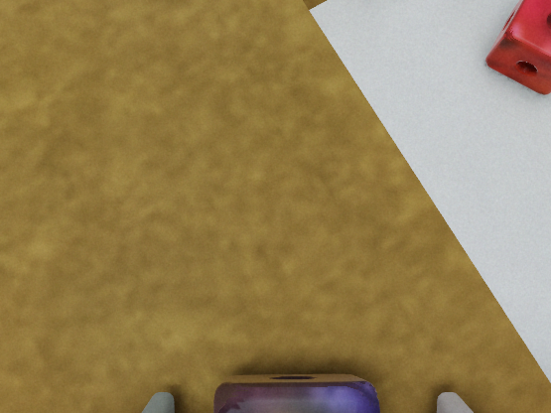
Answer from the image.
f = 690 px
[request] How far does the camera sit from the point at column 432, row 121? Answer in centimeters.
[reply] 31.7
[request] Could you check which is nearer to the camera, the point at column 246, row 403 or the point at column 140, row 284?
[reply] point at column 246, row 403
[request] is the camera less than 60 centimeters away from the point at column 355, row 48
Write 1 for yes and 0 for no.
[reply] 1
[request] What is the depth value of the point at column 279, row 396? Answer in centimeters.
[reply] 14.5
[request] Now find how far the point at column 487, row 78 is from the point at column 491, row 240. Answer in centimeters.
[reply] 7.6
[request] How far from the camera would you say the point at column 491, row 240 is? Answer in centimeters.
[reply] 30.7
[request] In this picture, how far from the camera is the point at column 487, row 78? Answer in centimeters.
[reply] 32.1
